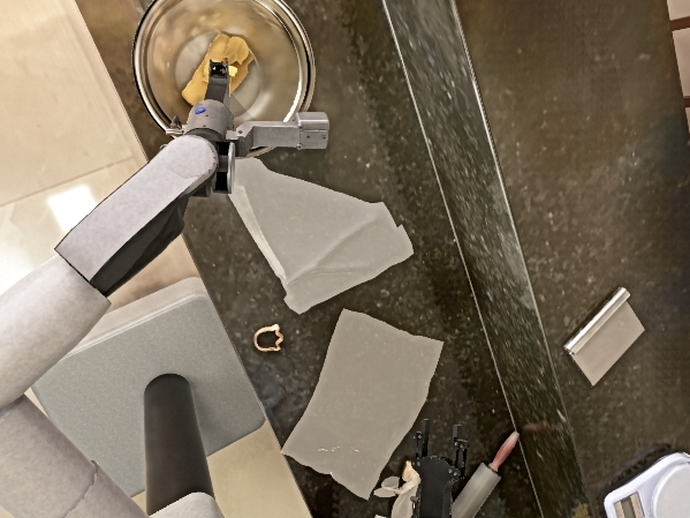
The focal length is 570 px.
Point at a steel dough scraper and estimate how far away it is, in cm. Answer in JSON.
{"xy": [618, 325], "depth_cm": 105.1}
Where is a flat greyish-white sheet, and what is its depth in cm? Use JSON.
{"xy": [362, 398], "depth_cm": 113.5}
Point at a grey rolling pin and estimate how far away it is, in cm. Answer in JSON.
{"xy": [474, 501], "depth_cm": 122.1}
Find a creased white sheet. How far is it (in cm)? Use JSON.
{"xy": [345, 233], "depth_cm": 105.3}
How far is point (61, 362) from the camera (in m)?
1.49
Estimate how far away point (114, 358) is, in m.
1.54
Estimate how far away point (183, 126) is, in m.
0.72
